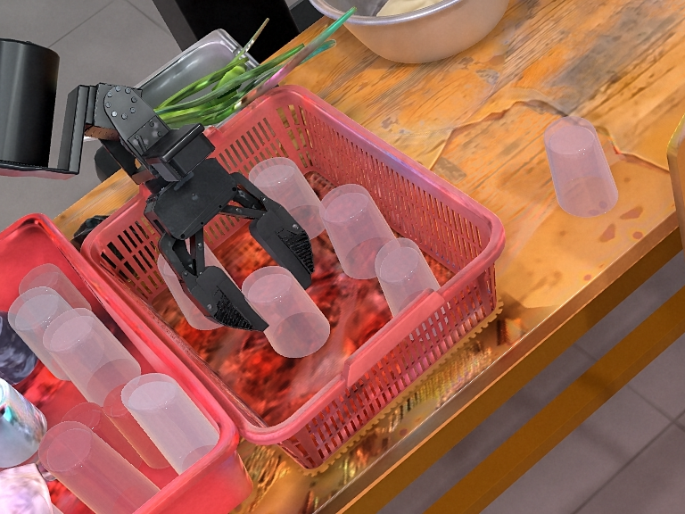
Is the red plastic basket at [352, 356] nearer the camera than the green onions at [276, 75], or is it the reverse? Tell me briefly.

The red plastic basket.

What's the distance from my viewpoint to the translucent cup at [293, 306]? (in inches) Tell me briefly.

Around 47.1 in.

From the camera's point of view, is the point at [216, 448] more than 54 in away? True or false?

false

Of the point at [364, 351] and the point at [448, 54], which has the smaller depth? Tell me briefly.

the point at [364, 351]

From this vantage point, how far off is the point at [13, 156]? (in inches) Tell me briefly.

43.3 in or so.

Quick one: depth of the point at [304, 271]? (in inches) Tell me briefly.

48.1 in or so.

